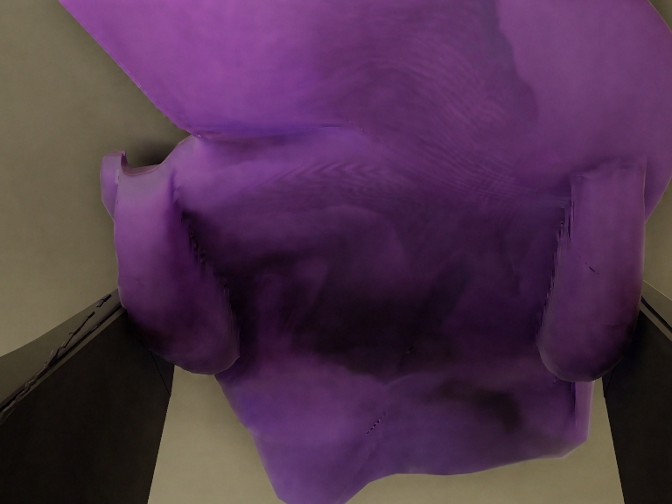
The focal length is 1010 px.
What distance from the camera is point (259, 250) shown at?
141 millimetres

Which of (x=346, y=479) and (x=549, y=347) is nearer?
(x=549, y=347)

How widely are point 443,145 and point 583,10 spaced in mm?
23

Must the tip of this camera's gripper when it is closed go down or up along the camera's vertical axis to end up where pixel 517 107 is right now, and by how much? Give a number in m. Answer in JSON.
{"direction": "up", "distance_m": 0.018}

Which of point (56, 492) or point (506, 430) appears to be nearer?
point (56, 492)

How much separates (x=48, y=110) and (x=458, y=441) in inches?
3.32

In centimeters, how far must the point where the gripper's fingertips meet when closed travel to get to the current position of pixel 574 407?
4.4

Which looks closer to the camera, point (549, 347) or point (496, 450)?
point (549, 347)

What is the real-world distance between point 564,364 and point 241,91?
5.3cm

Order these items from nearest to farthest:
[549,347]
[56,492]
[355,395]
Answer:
[56,492]
[549,347]
[355,395]

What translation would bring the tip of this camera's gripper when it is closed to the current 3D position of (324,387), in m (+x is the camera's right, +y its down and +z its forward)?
(-0.009, 0.021, 0.018)

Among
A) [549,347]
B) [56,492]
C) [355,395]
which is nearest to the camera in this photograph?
[56,492]

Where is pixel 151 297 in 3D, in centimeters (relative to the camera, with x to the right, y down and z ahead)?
(-2.3, 0.6, 12.6)

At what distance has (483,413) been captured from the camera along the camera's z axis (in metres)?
0.17

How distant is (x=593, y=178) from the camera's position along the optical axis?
0.12 metres

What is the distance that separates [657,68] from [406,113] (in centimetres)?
2.9

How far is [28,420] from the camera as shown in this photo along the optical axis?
101 millimetres

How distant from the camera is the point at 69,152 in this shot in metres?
0.14

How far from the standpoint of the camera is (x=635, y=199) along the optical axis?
11.9 centimetres

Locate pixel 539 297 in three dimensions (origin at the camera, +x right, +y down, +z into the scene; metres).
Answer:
(0.028, 0.006, 0.137)

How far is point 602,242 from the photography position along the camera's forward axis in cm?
11.9

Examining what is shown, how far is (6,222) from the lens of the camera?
0.16 metres

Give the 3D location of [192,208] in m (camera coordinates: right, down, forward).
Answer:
(-0.018, -0.006, 0.130)

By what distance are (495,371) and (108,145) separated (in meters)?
0.07

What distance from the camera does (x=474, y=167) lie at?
122 mm

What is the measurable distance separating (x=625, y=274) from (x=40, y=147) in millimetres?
82

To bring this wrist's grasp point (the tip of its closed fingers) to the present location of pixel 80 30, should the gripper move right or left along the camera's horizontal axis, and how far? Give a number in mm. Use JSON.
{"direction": "left", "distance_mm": 39}
